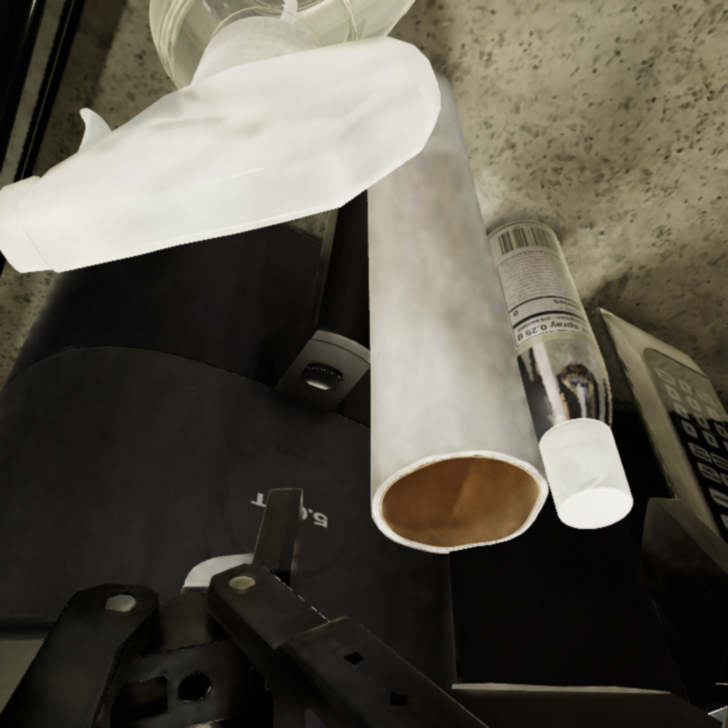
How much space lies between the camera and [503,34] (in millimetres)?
366

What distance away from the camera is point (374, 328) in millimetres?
231

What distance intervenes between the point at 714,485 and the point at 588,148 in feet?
0.688

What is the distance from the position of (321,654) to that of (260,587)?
0.081ft

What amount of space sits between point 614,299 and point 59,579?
40.4 cm

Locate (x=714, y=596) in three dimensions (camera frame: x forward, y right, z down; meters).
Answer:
(0.128, 0.066, 0.044)

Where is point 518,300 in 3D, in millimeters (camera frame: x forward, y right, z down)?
(388, 89, -36)

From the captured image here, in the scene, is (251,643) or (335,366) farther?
(335,366)

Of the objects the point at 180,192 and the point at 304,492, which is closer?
the point at 180,192

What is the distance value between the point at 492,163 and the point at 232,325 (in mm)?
194

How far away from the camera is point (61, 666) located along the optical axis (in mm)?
90

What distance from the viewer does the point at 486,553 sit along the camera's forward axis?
0.473 metres

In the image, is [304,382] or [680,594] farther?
[304,382]

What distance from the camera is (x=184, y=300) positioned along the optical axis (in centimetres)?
34.1

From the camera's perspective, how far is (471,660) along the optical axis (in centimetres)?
44.5

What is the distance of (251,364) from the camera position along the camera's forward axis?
333mm

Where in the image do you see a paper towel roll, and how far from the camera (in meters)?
(445,291), 0.220 meters

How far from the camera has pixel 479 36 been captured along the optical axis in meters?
0.367
